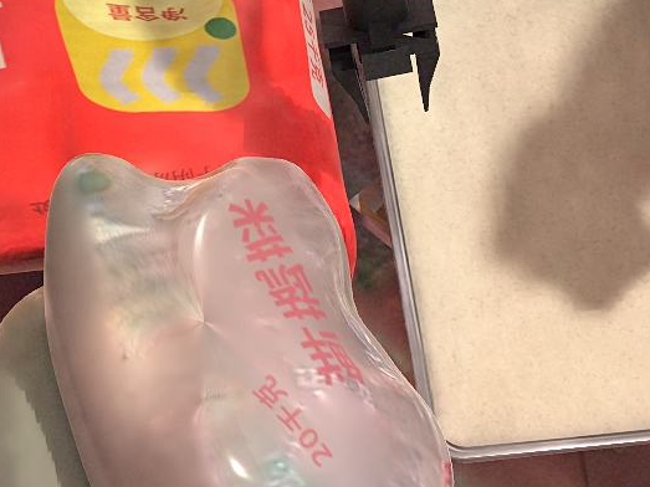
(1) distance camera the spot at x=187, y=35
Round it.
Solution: 3.1 m.
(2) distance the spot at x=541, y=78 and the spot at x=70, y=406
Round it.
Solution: 0.6 m.
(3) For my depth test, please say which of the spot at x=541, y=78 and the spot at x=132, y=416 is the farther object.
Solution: The spot at x=541, y=78.
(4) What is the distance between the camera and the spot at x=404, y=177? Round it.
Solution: 3.1 m.
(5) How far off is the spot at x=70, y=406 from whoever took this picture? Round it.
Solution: 2.8 m.
